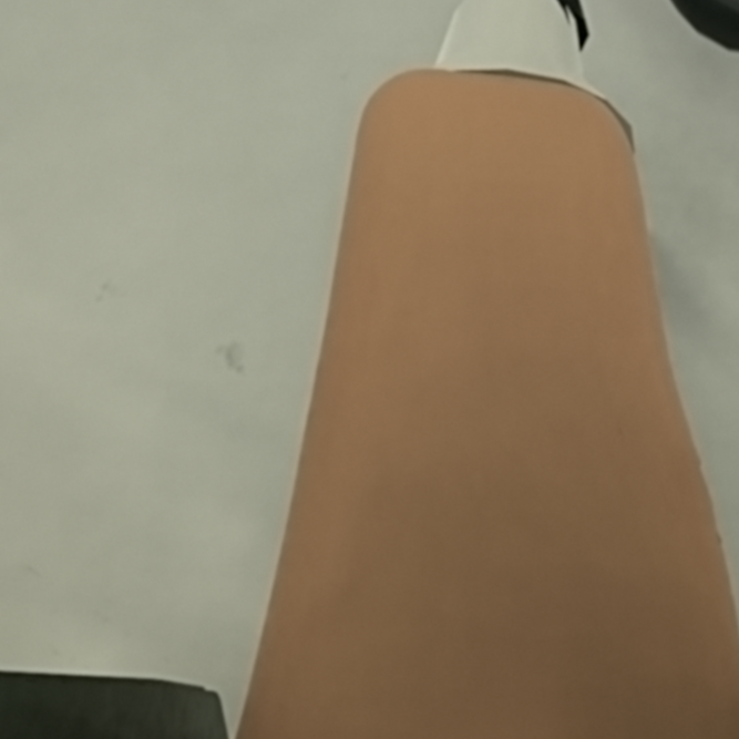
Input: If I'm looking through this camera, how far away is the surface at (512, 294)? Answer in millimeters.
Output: 79 mm
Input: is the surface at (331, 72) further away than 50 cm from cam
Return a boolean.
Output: false
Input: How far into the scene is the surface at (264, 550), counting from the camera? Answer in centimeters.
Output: 17.5 cm
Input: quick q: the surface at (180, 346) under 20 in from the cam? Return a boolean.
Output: true
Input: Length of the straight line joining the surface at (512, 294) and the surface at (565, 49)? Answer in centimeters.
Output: 4.5 cm
